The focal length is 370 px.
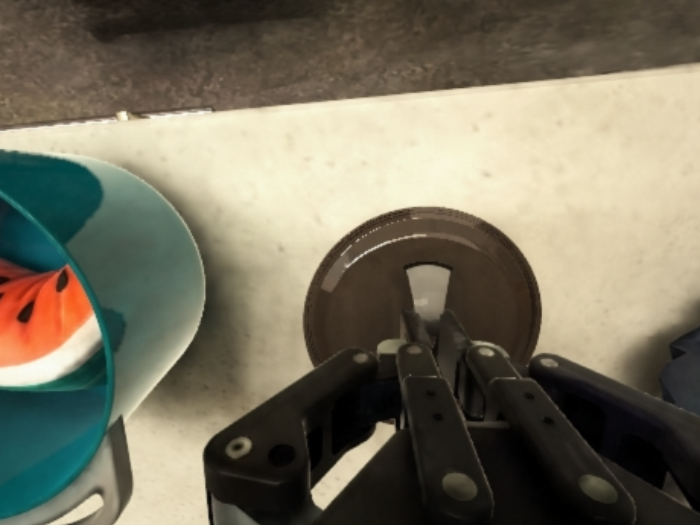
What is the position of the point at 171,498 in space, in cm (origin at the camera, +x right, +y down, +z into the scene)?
(-10.1, 13.2, 21.6)

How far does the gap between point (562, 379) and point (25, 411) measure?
0.679 ft

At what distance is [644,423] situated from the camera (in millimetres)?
96

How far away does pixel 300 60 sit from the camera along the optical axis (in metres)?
0.95

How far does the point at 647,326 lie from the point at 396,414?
146 mm

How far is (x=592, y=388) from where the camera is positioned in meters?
0.11

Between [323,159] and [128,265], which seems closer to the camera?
[128,265]

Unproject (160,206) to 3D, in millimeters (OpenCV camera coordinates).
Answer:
(-76, -23, 151)

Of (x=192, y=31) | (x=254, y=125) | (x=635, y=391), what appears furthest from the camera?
(x=192, y=31)

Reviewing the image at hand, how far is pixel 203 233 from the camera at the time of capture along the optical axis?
0.18m

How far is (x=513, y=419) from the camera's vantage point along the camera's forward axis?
3.53 inches

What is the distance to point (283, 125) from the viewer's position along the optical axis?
0.16m

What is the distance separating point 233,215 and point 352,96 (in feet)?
2.96

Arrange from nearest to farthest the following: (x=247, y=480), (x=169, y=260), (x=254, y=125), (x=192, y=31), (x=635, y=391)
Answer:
(x=247, y=480) → (x=635, y=391) → (x=169, y=260) → (x=254, y=125) → (x=192, y=31)

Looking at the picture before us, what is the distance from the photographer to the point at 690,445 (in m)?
0.09

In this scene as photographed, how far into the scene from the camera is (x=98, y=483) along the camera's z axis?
0.373ft

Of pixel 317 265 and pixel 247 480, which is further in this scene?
pixel 317 265

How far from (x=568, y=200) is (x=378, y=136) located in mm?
91

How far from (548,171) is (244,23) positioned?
39.94 inches

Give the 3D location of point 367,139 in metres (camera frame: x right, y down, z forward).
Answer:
(0.008, -0.055, 0.164)

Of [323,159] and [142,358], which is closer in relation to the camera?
[142,358]

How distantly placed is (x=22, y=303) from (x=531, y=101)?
0.22 m

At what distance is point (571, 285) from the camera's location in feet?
0.59
